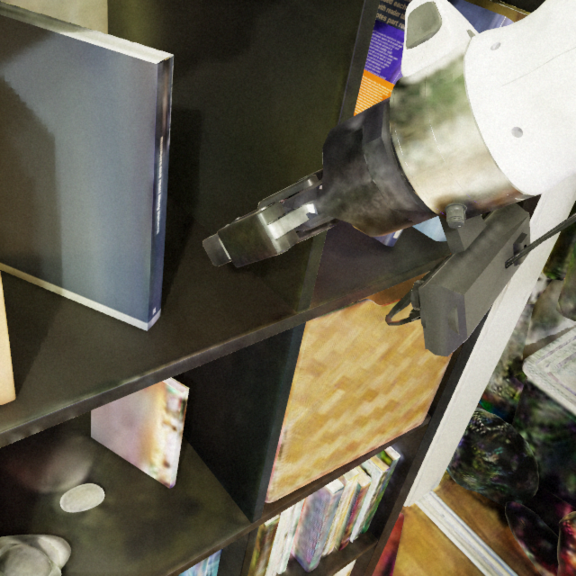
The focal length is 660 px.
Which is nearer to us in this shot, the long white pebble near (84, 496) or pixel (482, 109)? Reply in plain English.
Of pixel (482, 109) and the long white pebble near (84, 496), the one nearer the lens is pixel (482, 109).

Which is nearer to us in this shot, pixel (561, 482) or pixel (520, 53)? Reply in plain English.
Of pixel (520, 53) and pixel (561, 482), the one nearer the lens is pixel (520, 53).

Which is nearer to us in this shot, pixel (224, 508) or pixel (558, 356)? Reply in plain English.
Of pixel (558, 356) and pixel (224, 508), the one nearer the lens is pixel (224, 508).

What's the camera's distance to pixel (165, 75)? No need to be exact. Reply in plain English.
Pixel (165, 75) has a depth from the camera of 18 in.

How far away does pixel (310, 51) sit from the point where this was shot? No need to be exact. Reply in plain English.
Pixel (310, 51) appears at a camera distance of 20 in.

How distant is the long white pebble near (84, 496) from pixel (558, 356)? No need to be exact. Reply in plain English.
In the real scene, pixel (558, 356) and the long white pebble near (84, 496) are separated by 56 in, point to point.

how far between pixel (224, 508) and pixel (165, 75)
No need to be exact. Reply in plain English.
Going straight from pixel (224, 508) to pixel (165, 75) covers 23 in.

